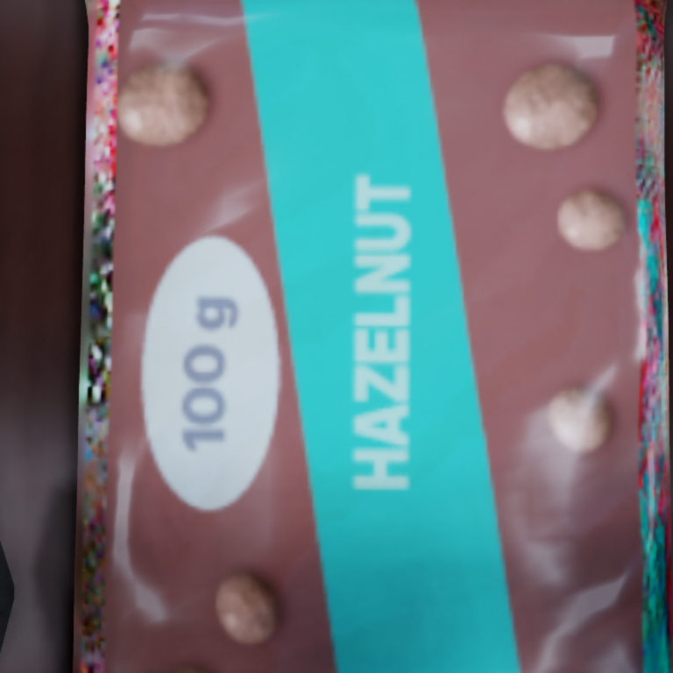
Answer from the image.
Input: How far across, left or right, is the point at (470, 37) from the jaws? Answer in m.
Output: 0.02m right
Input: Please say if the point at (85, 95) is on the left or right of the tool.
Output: left
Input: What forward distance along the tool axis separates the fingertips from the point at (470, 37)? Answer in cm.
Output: approximately 3cm
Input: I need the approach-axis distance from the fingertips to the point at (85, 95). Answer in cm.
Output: approximately 5cm
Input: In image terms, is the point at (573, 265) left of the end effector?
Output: no
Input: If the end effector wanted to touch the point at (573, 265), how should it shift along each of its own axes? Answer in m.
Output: 0.03m right; 0.04m up; 0.02m forward
